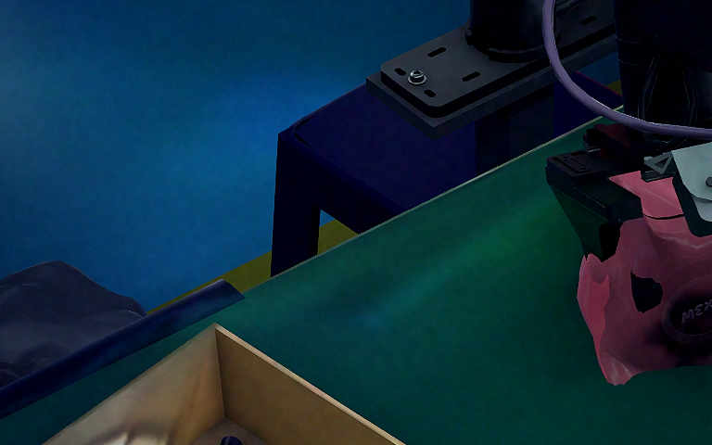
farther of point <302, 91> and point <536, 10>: Point <302, 91>.
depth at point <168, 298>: 2.53 meters.
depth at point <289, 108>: 2.82 meters.
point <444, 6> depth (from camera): 2.99 meters.
